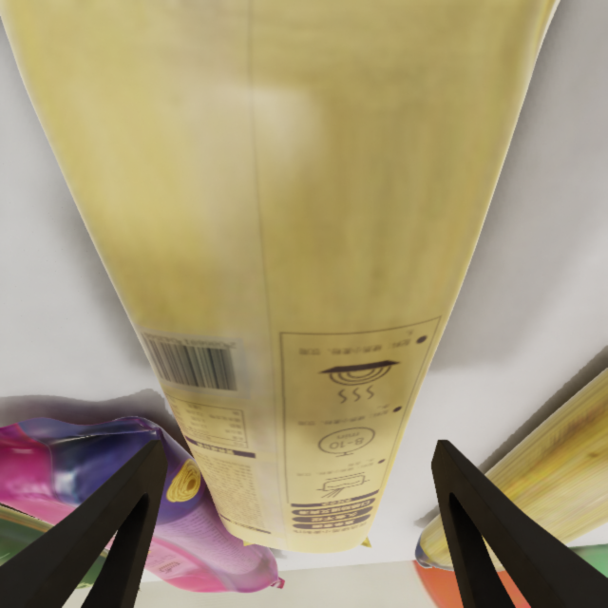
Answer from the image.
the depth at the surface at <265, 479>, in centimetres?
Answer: 14.0 cm
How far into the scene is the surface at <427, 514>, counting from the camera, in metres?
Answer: 0.264 m
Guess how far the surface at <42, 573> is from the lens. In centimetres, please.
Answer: 6.9 cm
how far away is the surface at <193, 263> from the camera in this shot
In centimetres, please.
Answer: 7.3 cm
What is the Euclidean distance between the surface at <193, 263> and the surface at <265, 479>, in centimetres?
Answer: 10.2 cm
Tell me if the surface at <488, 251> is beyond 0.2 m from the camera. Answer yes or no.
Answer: No
